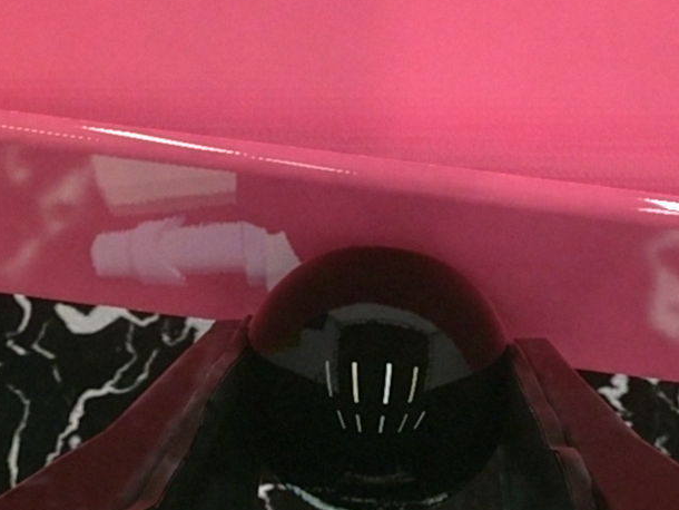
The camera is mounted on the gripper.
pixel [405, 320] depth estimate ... 12.8 centimetres
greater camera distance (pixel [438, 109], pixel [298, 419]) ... pixel [438, 109]
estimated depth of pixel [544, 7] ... 18.7 centimetres
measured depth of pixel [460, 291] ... 13.3 centimetres
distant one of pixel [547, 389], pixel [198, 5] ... pixel [198, 5]
